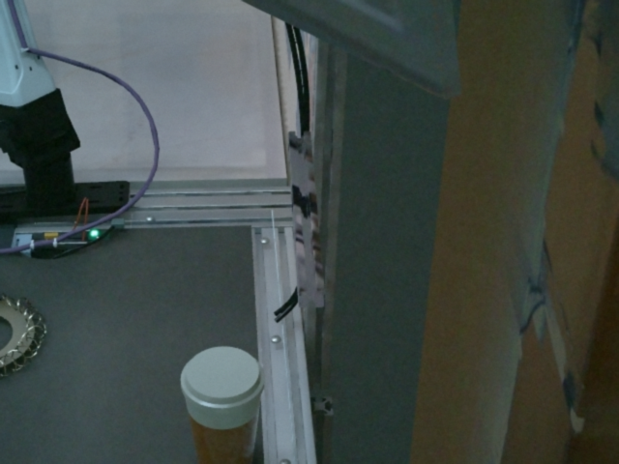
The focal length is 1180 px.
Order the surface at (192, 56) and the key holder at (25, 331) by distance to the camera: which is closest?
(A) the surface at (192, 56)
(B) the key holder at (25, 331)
(B) the key holder at (25, 331)
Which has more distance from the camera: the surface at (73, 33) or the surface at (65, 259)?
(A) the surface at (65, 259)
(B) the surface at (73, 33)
(B) the surface at (73, 33)
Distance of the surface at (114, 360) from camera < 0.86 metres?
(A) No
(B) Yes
(A) No
